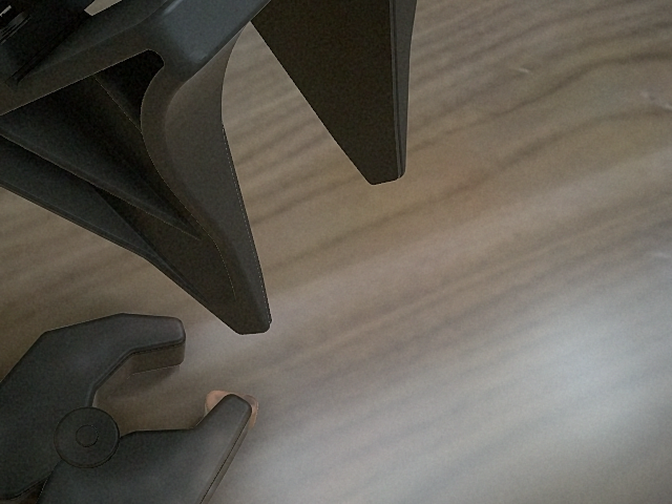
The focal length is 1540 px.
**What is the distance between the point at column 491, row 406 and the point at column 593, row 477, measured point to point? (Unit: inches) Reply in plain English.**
That's roughly 1.3 inches.

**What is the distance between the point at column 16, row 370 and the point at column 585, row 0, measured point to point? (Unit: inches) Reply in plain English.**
That's roughly 8.7 inches.

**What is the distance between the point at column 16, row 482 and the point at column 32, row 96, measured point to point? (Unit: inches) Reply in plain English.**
That's roughly 6.2 inches.

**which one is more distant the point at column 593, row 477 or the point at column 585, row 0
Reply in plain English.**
The point at column 585, row 0 is deeper.

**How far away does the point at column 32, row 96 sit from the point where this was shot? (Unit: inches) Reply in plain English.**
Estimated at 10.2 inches.

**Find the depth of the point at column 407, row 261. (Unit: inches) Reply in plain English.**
Estimated at 17.6 inches.

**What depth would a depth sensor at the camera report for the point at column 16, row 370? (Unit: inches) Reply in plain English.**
Looks like 15.8 inches.

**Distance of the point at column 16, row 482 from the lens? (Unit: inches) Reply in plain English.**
It's 15.3 inches away.

